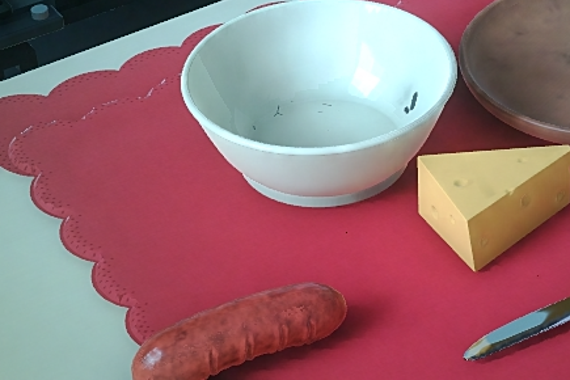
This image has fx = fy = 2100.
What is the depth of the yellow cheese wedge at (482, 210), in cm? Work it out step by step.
Real size ≈ 6.9 cm
Edge pixels: (420, 215), (568, 204)
Apparent size = sqrt((568 - 420)^2 + (215 - 204)^2) = 148 px
Depth = focal length * real size / apparent size = 2100 * 6.9 / 148 = 97.9 cm
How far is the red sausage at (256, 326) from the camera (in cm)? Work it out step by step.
Real size ≈ 9.6 cm
Edge pixels: (131, 369), (344, 297)
Apparent size = sqrt((344 - 131)^2 + (369 - 297)^2) = 225 px
Depth = focal length * real size / apparent size = 2100 * 9.6 / 225 = 89.6 cm
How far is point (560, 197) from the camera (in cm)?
96.5
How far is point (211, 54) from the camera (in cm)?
101.1
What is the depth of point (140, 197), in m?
0.995
